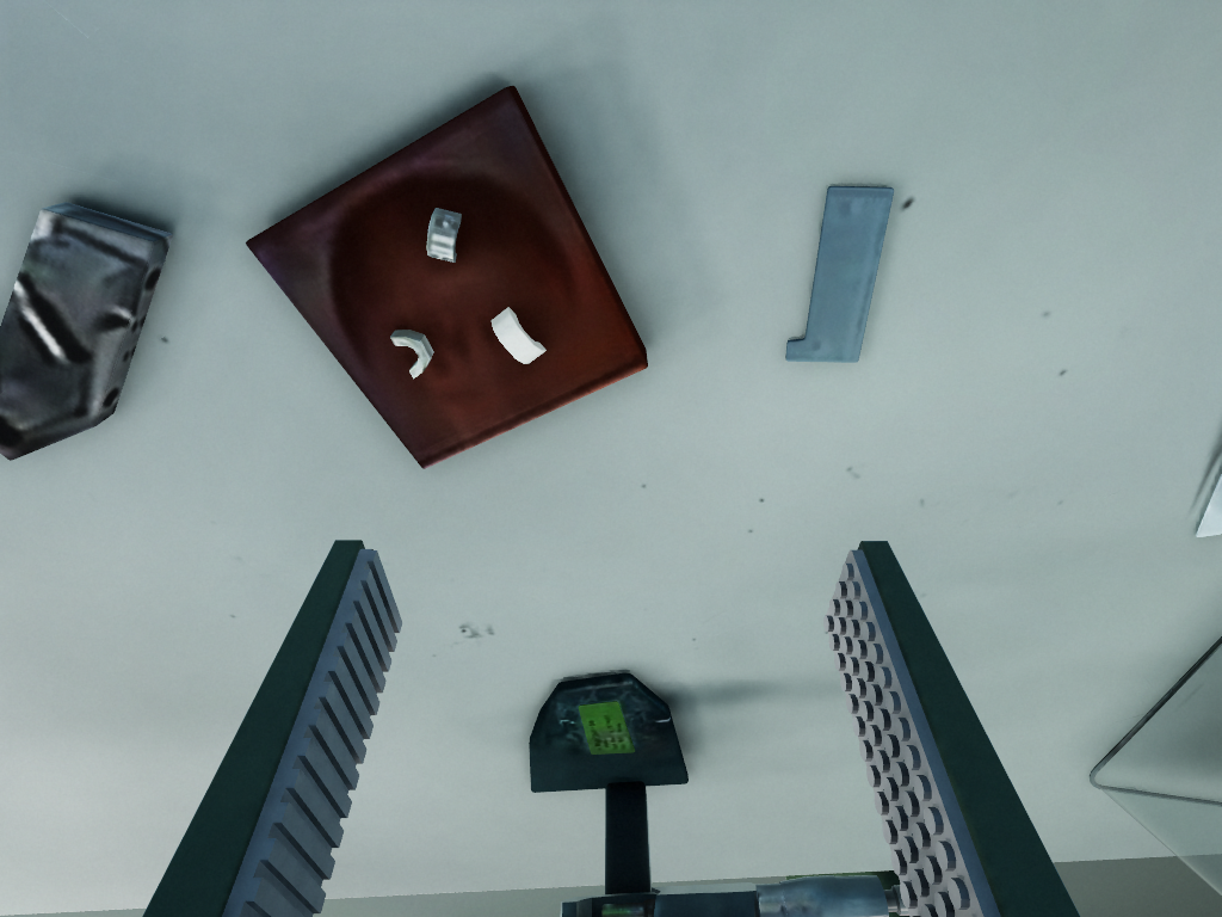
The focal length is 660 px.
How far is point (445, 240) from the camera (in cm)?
21.3
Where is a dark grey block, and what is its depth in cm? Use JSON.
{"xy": [76, 373], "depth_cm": 24.9}
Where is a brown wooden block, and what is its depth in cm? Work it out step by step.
Position in the image: (543, 251)
Endpoints: (379, 162), (512, 428)
Size in the image = sqrt((512 - 379)**2 + (428 - 162)**2) = 297 px
True size ~ 10.1 cm
Depth = focal length * true size / size in the image = 660 * 10.1 / 297 = 22.4 cm
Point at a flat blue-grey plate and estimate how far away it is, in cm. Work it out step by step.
Position in the image: (832, 284)
Endpoints: (820, 361), (857, 186)
Size in the image = sqrt((857 - 820)**2 + (361 - 186)**2) = 179 px
True size ~ 6.4 cm
Depth = focal length * true size / size in the image = 660 * 6.4 / 179 = 23.6 cm
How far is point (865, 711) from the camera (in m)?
0.11
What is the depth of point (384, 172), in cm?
21.0
